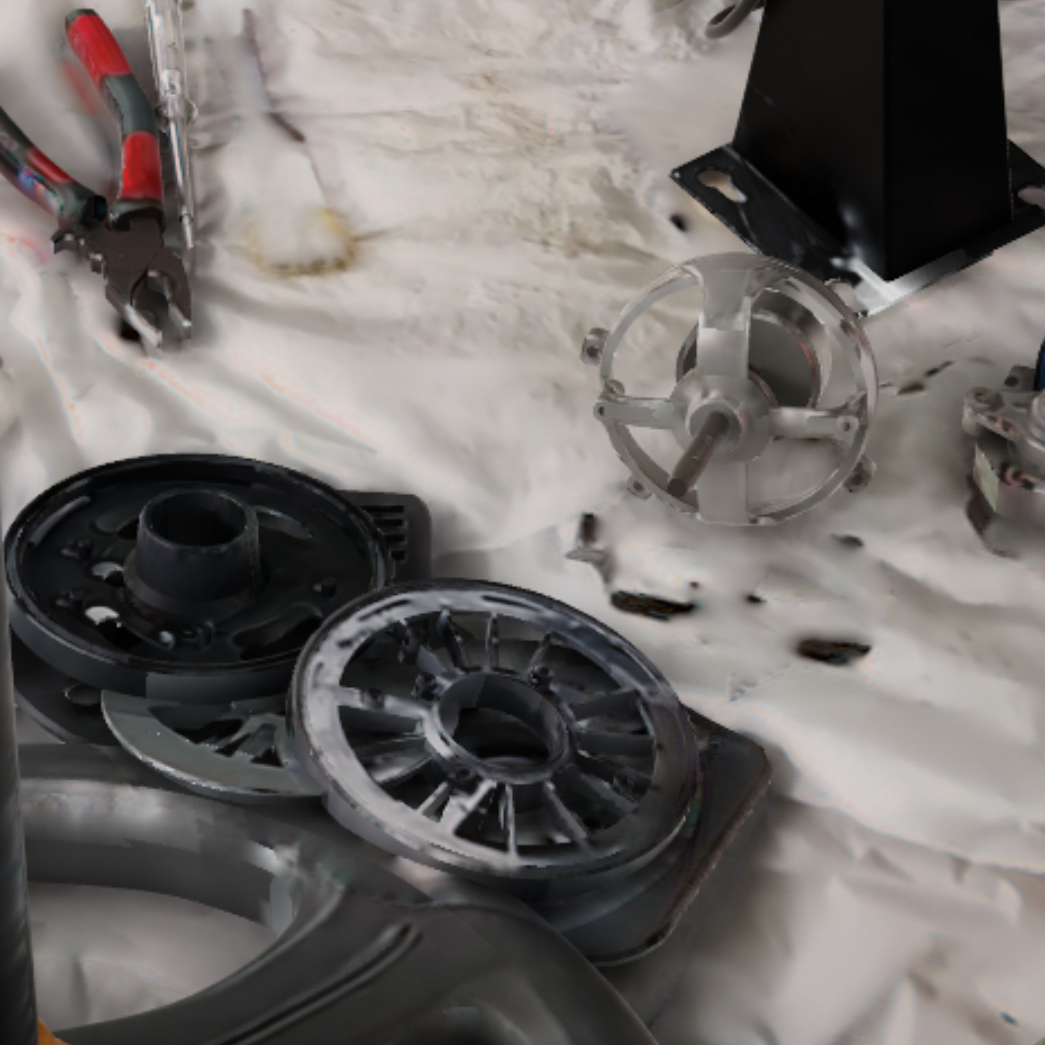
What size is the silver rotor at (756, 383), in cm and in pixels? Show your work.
Physical size ≈ 8.8 cm
Edge pixels: (611, 446), (867, 335)
Size in pixels = √((867 − 611)² + (446 − 335)²) = 279 px
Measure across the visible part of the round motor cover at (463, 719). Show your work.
Physical size ≈ 13.7 cm
Edge pixels: (310, 635), (718, 859)
Size in pixels = √((718 − 310)² + (859 − 635)²) = 465 px
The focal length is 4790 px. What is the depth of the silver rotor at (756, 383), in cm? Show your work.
Distance = focal length × physical size / size in pixels = 4790 × 8.8 / 279 = 151.1 cm
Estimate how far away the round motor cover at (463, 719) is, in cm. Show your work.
Distance = focal length × physical size / size in pixels = 4790 × 13.7 / 465 = 141.1 cm
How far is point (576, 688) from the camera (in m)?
1.439
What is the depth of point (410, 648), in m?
1.421
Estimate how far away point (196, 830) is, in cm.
136.6
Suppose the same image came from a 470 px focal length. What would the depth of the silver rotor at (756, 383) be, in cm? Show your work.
Distance = focal length × physical size / size in pixels = 470 × 8.8 / 279 = 14.8 cm
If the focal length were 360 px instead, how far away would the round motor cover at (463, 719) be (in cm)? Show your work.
Distance = focal length × physical size / size in pixels = 360 × 13.7 / 465 = 10.6 cm
